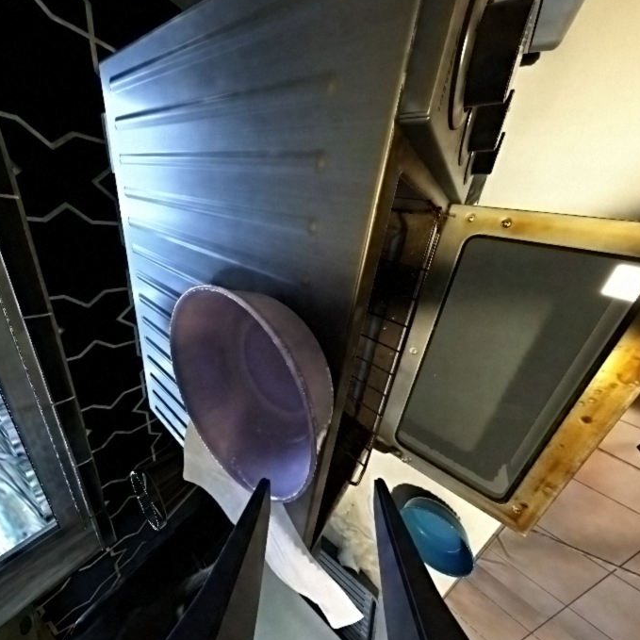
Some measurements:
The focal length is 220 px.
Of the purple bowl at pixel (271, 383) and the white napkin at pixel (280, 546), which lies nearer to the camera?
the purple bowl
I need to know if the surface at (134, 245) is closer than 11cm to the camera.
no
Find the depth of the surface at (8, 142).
24.9cm
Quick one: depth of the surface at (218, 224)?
15.4cm
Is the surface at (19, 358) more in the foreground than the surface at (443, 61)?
no
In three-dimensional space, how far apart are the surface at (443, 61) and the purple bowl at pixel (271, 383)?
17.4cm
